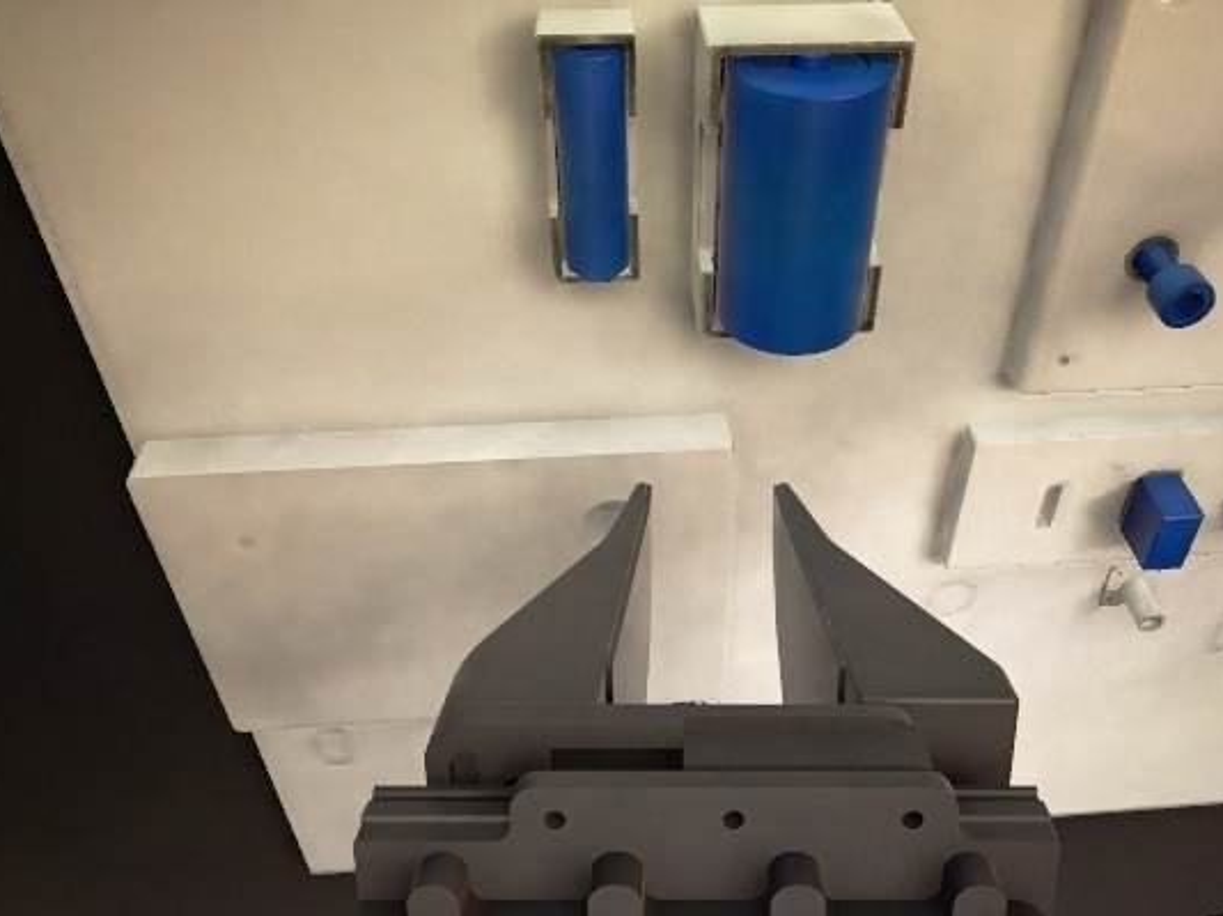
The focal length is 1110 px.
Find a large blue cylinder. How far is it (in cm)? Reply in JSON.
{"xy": [818, 111], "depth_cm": 20.2}
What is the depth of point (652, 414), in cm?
28.8
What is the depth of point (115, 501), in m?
0.304
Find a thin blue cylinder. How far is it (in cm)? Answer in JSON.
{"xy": [593, 88], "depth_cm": 21.4}
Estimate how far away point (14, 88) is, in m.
0.219
